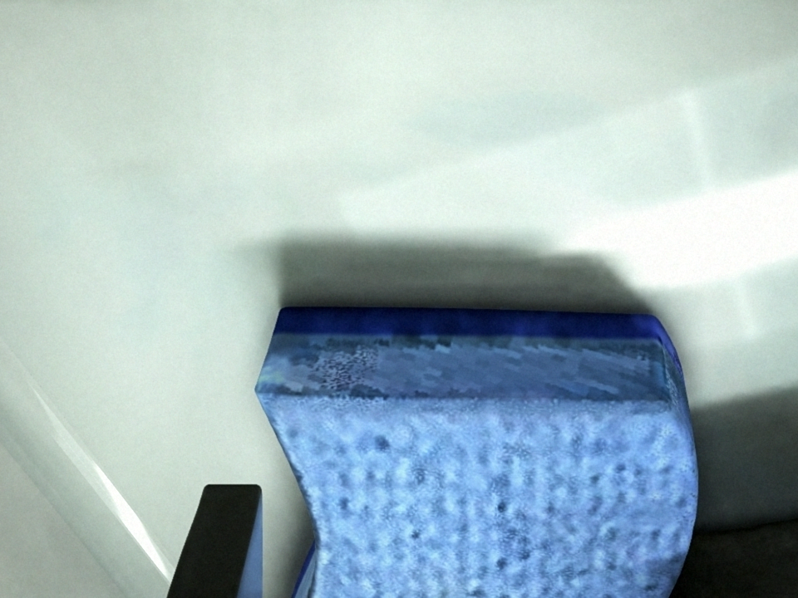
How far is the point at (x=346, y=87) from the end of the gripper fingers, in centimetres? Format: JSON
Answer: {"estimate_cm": 7.5}
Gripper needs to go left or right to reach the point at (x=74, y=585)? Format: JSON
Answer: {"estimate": "left"}
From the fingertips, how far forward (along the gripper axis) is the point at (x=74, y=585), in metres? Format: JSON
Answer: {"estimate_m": 0.050}
